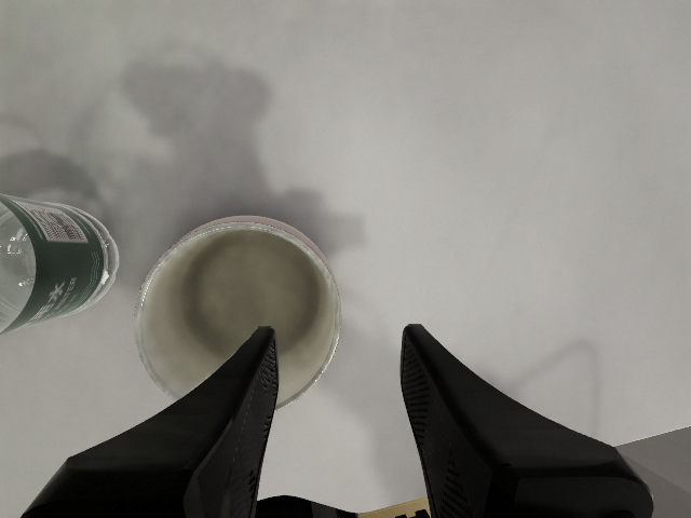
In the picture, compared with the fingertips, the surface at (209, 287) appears higher.
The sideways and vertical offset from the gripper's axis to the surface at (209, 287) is 7.8 centimetres to the left and 2.1 centimetres down.
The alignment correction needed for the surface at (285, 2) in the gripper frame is 3.2 centimetres to the left and 14.3 centimetres up.
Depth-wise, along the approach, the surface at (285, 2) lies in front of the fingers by 16.5 centimetres.
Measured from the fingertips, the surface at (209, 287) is 12.2 centimetres away.
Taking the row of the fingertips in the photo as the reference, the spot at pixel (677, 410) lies below it.
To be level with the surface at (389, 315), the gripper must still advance 10.9 centimetres.
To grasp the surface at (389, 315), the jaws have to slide right.
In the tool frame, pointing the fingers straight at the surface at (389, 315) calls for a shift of 3.5 centimetres to the right and 5.2 centimetres down.
